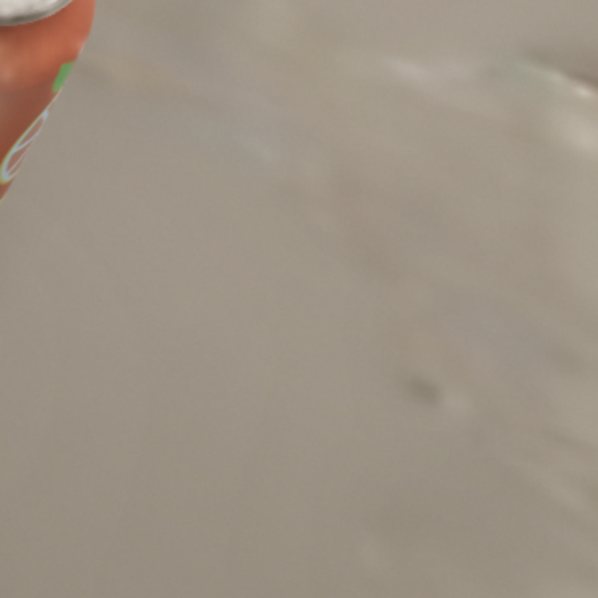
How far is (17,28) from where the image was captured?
60.5cm

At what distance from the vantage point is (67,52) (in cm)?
62.0

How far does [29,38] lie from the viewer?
1.998 feet

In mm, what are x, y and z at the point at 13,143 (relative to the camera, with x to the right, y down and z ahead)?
(-61, -33, 636)

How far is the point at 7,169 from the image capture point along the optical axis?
2.123 feet

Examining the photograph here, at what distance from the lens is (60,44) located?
61.7cm

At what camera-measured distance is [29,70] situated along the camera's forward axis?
0.613 m

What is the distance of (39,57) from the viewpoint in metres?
0.613

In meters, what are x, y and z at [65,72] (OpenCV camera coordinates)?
(-0.049, -0.048, 0.626)

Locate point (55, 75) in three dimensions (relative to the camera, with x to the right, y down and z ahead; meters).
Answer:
(-0.051, -0.047, 0.621)

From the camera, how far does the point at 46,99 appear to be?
0.629 m

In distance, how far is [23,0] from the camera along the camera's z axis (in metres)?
0.610
